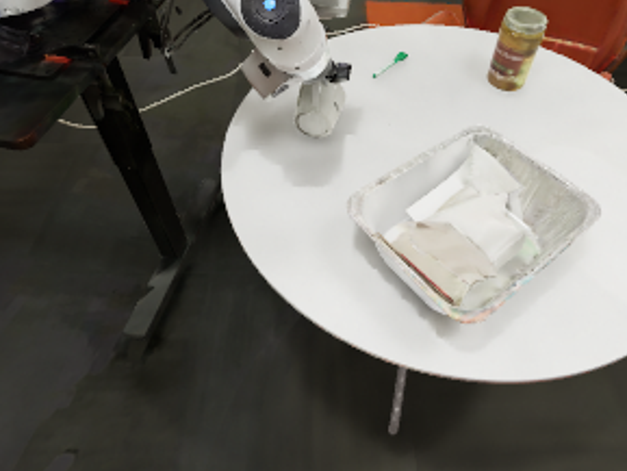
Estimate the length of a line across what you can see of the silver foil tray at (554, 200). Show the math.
Real span ≈ 25.9 cm
Edge pixels: (421, 152), (531, 277)
Span in the image = √((531 − 421)² + (277 − 152)²) = 167 px
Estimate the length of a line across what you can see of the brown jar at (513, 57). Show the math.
Real span ≈ 13.0 cm
Edge pixels: (504, 90), (521, 33)
Span in the image = √((521 − 504)² + (90 − 33)²) = 59 px
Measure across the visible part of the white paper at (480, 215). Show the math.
Real span ≈ 16.9 cm
Edge pixels: (444, 180), (518, 253)
Span in the image = √((518 − 444)² + (253 − 180)²) = 104 px
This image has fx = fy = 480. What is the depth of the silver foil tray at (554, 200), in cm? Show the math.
Distance = focal length × real span / span in the image = 480 × 25.9 / 167 = 74.4 cm
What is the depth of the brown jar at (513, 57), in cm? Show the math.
Distance = focal length × real span / span in the image = 480 × 13.0 / 59 = 105.8 cm
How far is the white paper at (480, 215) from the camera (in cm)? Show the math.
Distance = focal length × real span / span in the image = 480 × 16.9 / 104 = 78.0 cm
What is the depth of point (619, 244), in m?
0.801
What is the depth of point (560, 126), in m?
0.992
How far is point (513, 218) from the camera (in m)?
0.825
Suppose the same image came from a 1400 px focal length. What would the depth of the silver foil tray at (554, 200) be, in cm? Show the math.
Distance = focal length × real span / span in the image = 1400 × 25.9 / 167 = 217.1 cm
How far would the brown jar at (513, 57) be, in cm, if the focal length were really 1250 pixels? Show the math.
Distance = focal length × real span / span in the image = 1250 × 13.0 / 59 = 275.4 cm
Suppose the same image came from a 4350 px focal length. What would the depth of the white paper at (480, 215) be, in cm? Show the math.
Distance = focal length × real span / span in the image = 4350 × 16.9 / 104 = 706.9 cm
